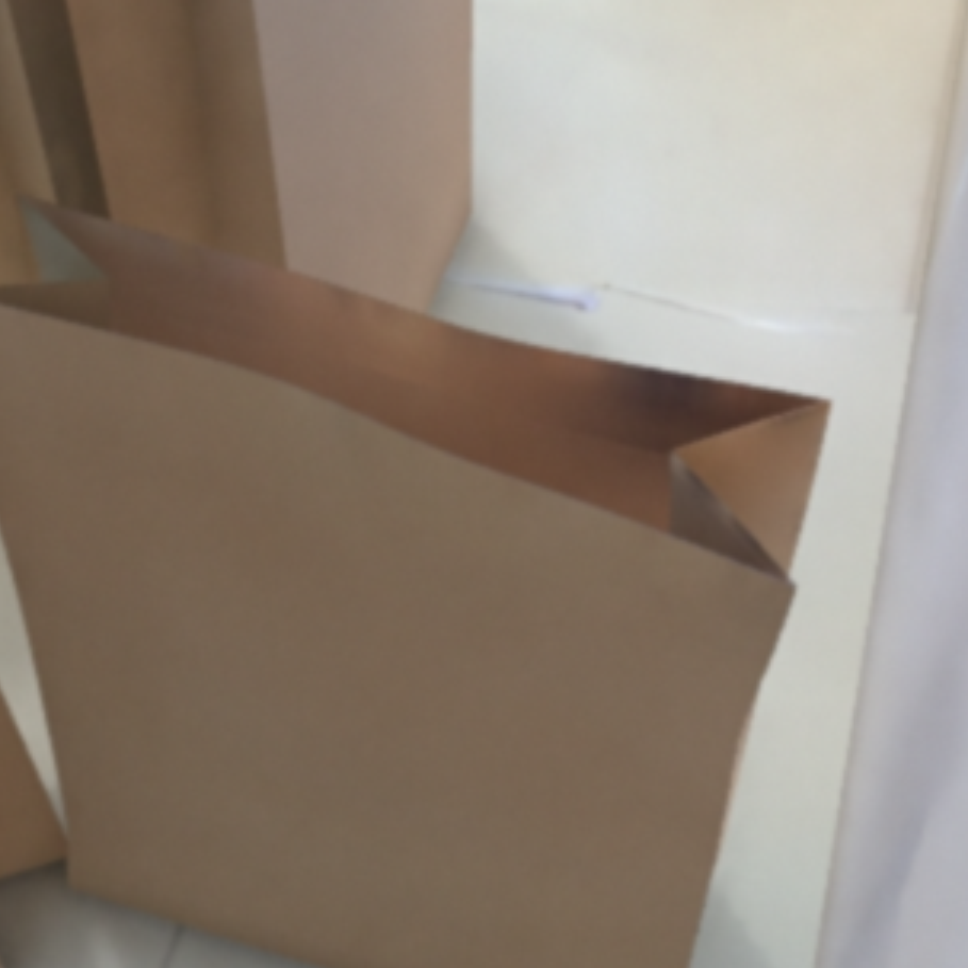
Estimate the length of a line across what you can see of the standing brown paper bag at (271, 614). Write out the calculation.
True span ≈ 20.9 cm
Opposite edges: (3, 546), (747, 736)
Span in pixels = √((747 − 3)² + (736 − 546)²) = 768 px
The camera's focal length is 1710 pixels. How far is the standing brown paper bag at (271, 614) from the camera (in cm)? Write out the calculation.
Distance from the camera = focal length × true span ÷ span in pixels = 1710 × 20.9 ÷ 768 = 46.5 cm
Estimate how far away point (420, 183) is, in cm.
70.5
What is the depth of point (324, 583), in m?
0.444
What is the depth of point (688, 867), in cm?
47.7
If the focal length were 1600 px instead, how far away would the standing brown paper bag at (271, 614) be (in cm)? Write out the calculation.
Distance from the camera = focal length × true span ÷ span in pixels = 1600 × 20.9 ÷ 768 = 43.5 cm
